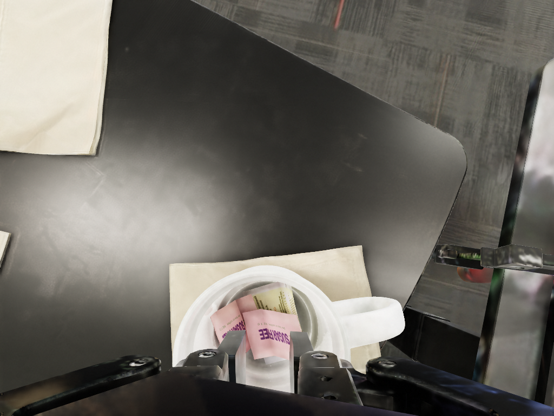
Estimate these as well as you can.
### Please give the three-axis offset from the jaws to point 4,268. Measure in millimetres.
222 left, 26 up, 148 forward

### In the image seen by the wrist camera, must the arm shift upward or downward to aim at point 252,97?
up

### Which one is the hand closer to, point 184,293 or the pink packet seen at 262,342?
pink packet seen at 262,342

### How far in the gripper's pointing direction does point 252,97 lie beyond the fingertips in millimetres? Digits only.
151

